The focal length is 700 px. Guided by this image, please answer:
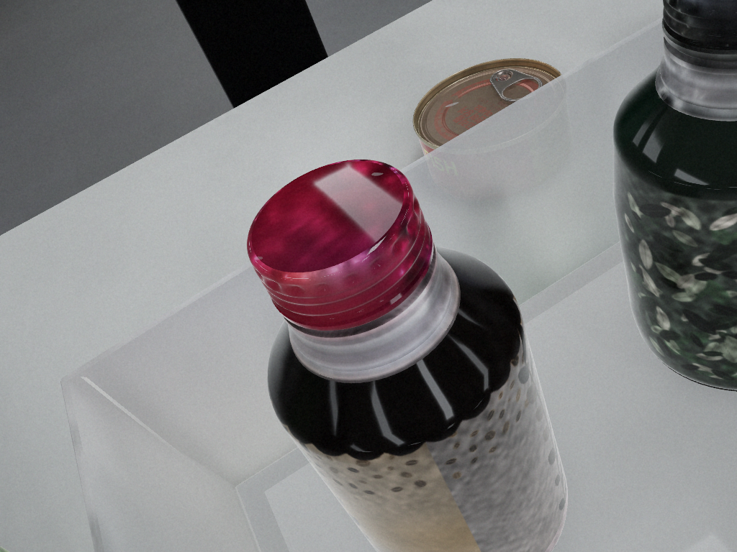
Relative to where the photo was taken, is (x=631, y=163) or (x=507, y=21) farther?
(x=507, y=21)

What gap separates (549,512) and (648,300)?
0.239 ft

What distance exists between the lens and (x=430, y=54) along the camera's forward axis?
1.513 ft

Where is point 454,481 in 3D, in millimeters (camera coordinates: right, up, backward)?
(20, -47, -159)

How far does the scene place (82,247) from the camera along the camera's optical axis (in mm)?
434

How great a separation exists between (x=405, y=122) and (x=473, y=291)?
0.884 feet

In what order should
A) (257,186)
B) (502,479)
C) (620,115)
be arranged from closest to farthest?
(502,479) → (620,115) → (257,186)

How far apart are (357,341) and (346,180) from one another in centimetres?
3.4

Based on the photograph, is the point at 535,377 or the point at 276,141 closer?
the point at 535,377

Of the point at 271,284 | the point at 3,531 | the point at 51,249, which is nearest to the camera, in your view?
the point at 271,284

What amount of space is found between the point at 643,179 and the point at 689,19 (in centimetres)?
4.1

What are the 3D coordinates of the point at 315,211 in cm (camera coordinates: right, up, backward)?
(-1.1, 1.3, -14.5)

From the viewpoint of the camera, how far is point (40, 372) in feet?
1.188

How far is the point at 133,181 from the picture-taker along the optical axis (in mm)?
472

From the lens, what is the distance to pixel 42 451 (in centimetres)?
32.2

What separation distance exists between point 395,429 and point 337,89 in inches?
14.05

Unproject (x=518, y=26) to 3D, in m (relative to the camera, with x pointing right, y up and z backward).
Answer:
(0.096, 0.159, -0.449)

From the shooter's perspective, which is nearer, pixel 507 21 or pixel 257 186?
pixel 257 186

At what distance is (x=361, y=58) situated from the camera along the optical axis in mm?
488

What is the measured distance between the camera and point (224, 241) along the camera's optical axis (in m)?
0.390

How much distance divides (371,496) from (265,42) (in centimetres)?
84.6

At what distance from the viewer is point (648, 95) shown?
0.189 m

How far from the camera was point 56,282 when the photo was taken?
41.6 cm
